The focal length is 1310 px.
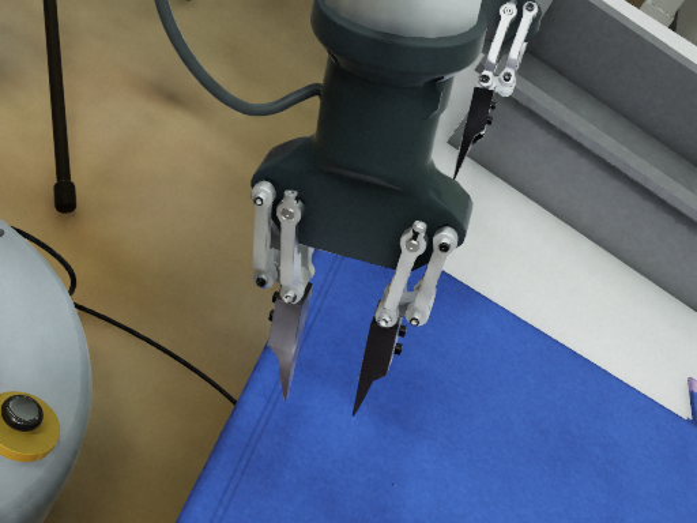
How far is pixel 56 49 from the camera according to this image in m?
2.00

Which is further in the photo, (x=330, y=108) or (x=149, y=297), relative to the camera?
(x=149, y=297)

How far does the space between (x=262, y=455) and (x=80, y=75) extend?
161.0 cm

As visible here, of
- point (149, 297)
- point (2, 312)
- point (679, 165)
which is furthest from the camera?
point (149, 297)

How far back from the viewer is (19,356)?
1.32 meters

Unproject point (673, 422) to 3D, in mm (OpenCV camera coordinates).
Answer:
(222, 110, 893)

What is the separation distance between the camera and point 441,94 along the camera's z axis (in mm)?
506

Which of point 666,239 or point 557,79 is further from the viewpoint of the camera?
point 557,79

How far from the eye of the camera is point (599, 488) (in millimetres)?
800

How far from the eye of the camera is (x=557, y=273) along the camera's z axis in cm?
97.2

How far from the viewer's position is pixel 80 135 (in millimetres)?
2067

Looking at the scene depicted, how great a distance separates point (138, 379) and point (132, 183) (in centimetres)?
41.3

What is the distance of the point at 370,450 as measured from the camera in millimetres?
724

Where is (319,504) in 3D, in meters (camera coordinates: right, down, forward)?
(-0.015, 0.125, 0.675)

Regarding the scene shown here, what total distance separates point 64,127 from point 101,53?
348 mm

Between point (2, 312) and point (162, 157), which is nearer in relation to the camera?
point (2, 312)

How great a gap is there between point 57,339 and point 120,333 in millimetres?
431

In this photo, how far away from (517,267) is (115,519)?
0.79 meters

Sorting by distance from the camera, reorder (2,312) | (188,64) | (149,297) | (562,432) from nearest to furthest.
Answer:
1. (188,64)
2. (562,432)
3. (2,312)
4. (149,297)

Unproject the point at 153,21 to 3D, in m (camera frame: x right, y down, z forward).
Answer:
(-0.362, -0.445, 2.423)

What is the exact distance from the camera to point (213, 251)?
2020 mm

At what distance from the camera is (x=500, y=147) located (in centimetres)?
102.0

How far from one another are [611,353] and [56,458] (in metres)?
0.58
